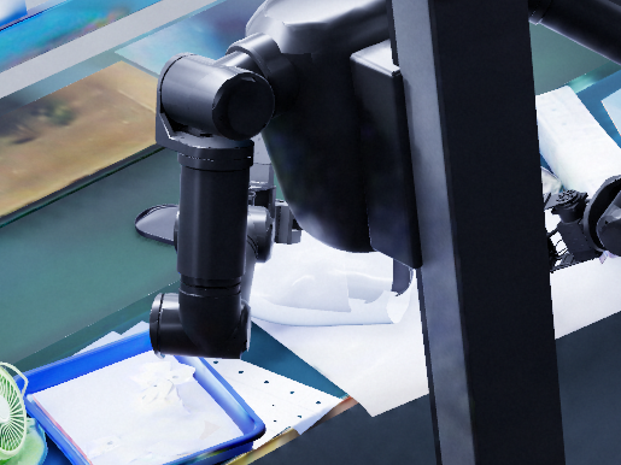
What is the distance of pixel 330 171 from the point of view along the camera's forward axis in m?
3.742

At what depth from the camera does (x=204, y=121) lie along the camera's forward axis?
3634 mm

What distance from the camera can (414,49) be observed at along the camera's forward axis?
11.733ft

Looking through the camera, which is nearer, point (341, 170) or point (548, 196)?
point (341, 170)

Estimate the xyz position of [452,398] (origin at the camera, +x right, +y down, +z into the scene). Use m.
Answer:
(0.180, 0.210, 3.823)

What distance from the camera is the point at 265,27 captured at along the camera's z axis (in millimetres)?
3694

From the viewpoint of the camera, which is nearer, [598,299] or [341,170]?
[341,170]

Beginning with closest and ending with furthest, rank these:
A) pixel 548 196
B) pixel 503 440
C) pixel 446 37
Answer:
pixel 446 37
pixel 503 440
pixel 548 196

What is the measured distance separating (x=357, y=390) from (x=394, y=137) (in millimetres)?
606

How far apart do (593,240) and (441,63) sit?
672 mm

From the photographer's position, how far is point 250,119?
363.1 cm

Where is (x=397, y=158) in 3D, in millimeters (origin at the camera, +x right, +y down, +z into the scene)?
(105, -90, 3672)

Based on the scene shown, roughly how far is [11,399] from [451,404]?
629mm

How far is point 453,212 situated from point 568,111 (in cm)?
104.6

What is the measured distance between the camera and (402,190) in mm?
3694

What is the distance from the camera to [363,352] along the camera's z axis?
4.246 meters

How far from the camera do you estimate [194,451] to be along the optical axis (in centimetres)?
403.0
